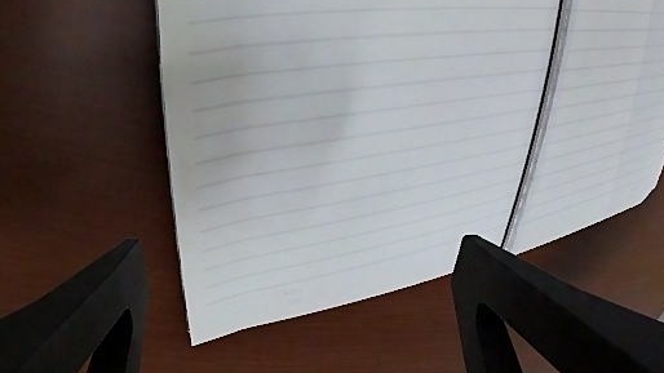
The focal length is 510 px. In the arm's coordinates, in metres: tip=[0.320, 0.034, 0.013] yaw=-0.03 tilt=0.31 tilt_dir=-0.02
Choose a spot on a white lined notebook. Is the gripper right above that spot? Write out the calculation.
White lined notebook: pixel (354, 40)
Spot straight below the gripper: (239, 148)
Gap right in the image: about 0.035 m
Gap up in the image: about 0.029 m
Image right, in the arm's axes = (cos(yaw), sin(yaw)) = (cos(-0.03), sin(-0.03)) = (1.000, -0.030)
Image up, in the arm's axes = (-sin(yaw), cos(yaw)) = (0.030, 1.000)
Move = gap right * image right + gap up * image up = 0.035 * (1.000, -0.030) + 0.029 * (0.030, 1.000) = (0.036, 0.028) m
New position = tip + move = (0.320, 0.034) + (0.036, 0.028) = (0.356, 0.062) m
Distance to move = sqrt(0.036^2 + 0.028^2) = 0.046 m
Lined up (within 0.02 m)? 0.046 >= 0.02, so no
